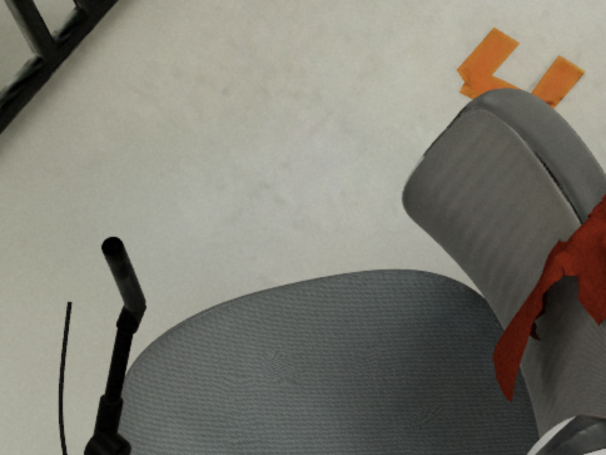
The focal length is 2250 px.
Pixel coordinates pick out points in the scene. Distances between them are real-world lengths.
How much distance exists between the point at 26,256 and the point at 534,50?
31.99 inches

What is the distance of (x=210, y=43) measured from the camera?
3.43 m

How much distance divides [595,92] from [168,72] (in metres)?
0.65

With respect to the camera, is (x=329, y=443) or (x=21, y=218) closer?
(x=329, y=443)

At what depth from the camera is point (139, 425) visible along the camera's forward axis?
8.557 feet

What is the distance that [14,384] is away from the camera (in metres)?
3.25

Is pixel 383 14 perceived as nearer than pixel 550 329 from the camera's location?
No

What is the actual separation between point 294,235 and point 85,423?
1.330 ft

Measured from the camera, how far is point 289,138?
334.5cm

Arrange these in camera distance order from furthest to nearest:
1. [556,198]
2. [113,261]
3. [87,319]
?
[87,319]
[556,198]
[113,261]

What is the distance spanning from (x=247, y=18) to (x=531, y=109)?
1.27 meters

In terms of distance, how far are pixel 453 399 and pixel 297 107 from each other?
0.90m

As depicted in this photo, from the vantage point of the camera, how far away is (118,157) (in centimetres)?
337.4

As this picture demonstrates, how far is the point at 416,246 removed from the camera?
324.8cm

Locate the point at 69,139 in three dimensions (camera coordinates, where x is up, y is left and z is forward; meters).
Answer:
(0.132, 0.352, 3.397)

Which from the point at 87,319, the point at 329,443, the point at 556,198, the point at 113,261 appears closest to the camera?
the point at 113,261

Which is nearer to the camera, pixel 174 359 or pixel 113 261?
pixel 113 261

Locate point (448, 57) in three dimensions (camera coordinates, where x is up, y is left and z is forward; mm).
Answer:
(255, -219, 3361)

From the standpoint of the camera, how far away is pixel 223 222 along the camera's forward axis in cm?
330.6

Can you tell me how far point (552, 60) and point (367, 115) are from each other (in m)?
0.29

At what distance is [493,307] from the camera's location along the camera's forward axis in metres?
2.47

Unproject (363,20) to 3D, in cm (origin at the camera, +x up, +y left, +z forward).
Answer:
(31.4, -9.2, 340.6)

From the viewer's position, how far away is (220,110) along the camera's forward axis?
3380 mm
